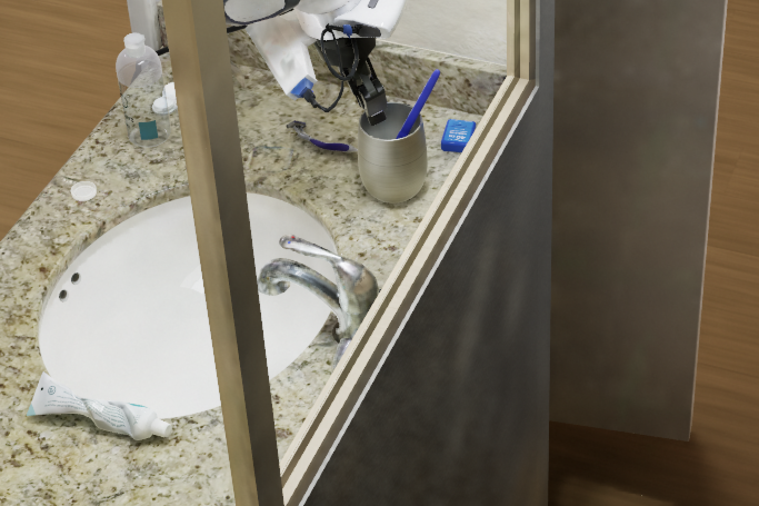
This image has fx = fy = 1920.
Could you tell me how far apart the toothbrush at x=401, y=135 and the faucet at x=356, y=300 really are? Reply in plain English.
The toothbrush at x=401, y=135 and the faucet at x=356, y=300 sit about 1.0 feet from each other.

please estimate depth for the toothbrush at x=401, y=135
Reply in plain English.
The toothbrush at x=401, y=135 lies at roughly 7.9 feet from the camera.

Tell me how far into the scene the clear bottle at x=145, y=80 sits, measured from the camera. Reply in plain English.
The distance between the lens and the clear bottle at x=145, y=80 is 8.1 feet.

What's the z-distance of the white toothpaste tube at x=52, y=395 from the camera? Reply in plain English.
Judging by eye, the white toothpaste tube at x=52, y=395 is 7.1 feet from the camera.

